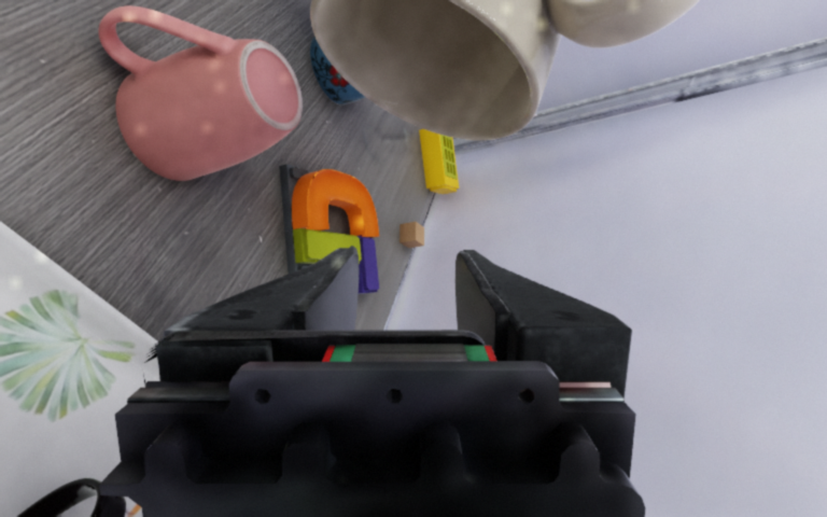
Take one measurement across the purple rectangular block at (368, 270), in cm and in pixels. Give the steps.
Actual span ≈ 6.3 cm
Endpoints: (368, 236), (368, 292)
Span in the image = 292 − 236 = 56 px
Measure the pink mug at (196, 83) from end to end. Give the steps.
Actual span ≈ 11.7 cm
Endpoints: (116, 101), (289, 64)
Span in the image = √((289 − 116)² + (101 − 64)²) = 177 px
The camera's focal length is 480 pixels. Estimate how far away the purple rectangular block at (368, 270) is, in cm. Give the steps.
Depth = focal length × actual span / span in the image = 480 × 6.3 / 56 = 54.0 cm
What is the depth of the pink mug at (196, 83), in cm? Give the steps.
Depth = focal length × actual span / span in the image = 480 × 11.7 / 177 = 31.7 cm
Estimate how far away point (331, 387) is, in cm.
7.3
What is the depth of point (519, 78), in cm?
20.8
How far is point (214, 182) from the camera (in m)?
0.391
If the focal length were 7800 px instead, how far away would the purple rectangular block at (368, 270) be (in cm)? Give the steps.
Depth = focal length × actual span / span in the image = 7800 × 6.3 / 56 = 877.5 cm
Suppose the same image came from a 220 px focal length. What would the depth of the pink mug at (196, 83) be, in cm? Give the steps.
Depth = focal length × actual span / span in the image = 220 × 11.7 / 177 = 14.5 cm
